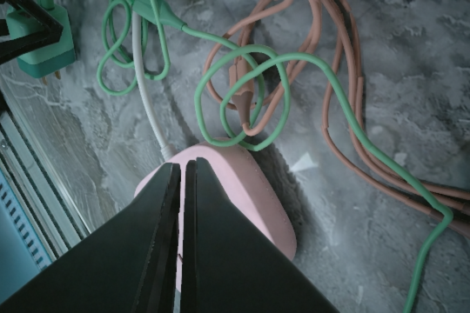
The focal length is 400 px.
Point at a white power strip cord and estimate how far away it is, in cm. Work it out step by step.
Location: (136, 23)
Endpoints: (132, 18), (160, 146)
Span in the image = √((160 - 132)² + (146 - 18)²) = 131 px
Physical span ≈ 8.7 cm
Depth = focal length · physical span / span in the image = 400 · 8.7 / 131 = 26.6 cm
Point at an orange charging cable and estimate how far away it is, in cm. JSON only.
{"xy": [353, 90], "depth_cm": 20.5}
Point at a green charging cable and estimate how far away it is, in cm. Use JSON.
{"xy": [165, 10], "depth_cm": 23.7}
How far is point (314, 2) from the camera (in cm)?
17.1
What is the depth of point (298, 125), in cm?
23.4
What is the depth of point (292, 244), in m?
0.242
